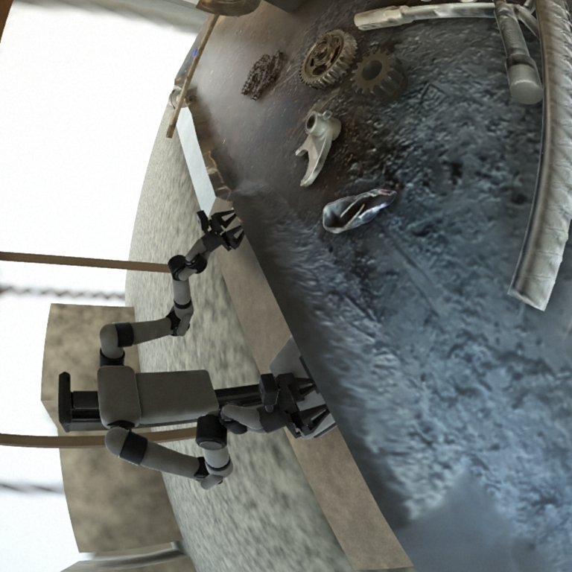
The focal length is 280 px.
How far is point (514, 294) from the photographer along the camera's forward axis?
0.270 feet

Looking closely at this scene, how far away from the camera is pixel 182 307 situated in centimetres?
92.3

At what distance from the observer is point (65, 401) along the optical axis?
63.0cm

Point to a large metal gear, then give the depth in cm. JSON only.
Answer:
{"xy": [340, 49], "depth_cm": 17.6}

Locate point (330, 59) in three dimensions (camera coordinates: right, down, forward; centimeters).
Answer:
(3.9, -19.8, 19.1)

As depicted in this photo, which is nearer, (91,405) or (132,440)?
(132,440)

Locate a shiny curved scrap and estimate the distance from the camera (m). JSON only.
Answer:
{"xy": [335, 214], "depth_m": 0.185}

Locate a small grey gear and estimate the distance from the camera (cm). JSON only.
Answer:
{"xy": [371, 83], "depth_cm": 14.3}

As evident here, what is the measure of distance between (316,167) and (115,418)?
0.86m

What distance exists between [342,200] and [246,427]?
48.6cm

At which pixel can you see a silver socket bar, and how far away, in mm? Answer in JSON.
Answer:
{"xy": [376, 21], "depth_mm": 144}

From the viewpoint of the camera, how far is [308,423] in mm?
476

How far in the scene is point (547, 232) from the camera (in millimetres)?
70

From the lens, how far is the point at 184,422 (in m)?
0.98

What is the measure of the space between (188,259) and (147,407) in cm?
49.0

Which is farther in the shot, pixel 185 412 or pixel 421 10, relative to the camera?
pixel 185 412

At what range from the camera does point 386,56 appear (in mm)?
131

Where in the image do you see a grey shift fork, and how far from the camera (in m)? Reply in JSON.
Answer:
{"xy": [325, 127], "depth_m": 0.188}

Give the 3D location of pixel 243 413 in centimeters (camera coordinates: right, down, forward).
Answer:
(-8.0, 23.8, 48.7)

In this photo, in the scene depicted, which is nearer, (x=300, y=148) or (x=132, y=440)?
(x=300, y=148)

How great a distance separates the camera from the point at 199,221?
73.9 cm

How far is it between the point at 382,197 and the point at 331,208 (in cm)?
4.3
